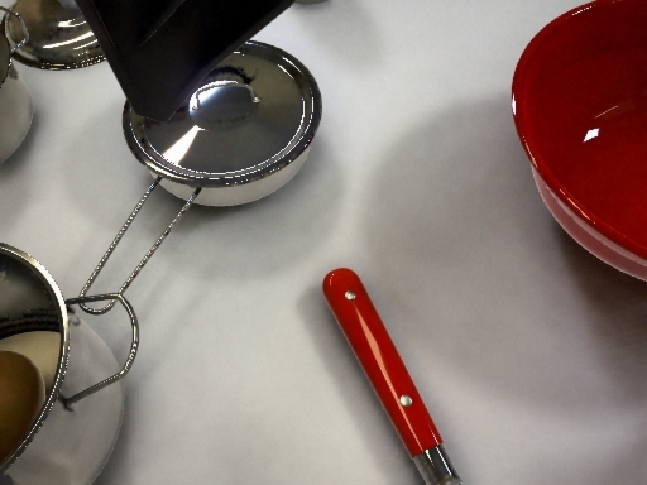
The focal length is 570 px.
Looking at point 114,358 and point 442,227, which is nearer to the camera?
point 114,358

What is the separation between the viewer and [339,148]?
0.305m

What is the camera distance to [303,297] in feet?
0.855

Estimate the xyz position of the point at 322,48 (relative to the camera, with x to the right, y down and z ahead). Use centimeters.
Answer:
(0.0, -11.8, 34.5)

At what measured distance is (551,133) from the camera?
0.287 meters

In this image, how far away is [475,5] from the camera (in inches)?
14.27

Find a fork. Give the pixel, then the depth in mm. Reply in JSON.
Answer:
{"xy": [410, 430], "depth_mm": 217}

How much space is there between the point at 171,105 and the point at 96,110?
0.492ft

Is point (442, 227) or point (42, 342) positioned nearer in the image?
point (42, 342)

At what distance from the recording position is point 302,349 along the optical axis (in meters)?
0.248

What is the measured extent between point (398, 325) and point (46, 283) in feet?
0.469

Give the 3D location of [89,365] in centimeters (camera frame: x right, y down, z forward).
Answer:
(-8.3, 4.4, 20.1)

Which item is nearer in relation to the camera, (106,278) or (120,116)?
(106,278)

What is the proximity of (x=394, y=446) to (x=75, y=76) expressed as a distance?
10.84 inches

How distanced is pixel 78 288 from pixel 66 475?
0.094 m

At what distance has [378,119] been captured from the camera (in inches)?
12.40

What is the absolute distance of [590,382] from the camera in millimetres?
238

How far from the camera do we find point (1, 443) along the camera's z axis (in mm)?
197
